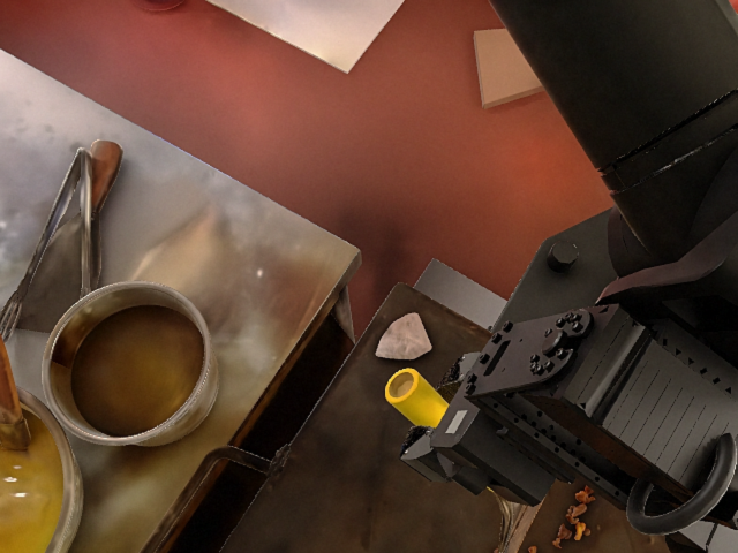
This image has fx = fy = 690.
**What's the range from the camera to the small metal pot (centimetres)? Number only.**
68.5

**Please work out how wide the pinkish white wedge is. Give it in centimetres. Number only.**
5.8

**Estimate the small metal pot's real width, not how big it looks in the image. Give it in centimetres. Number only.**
16.2

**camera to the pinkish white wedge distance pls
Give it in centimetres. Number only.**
71.4

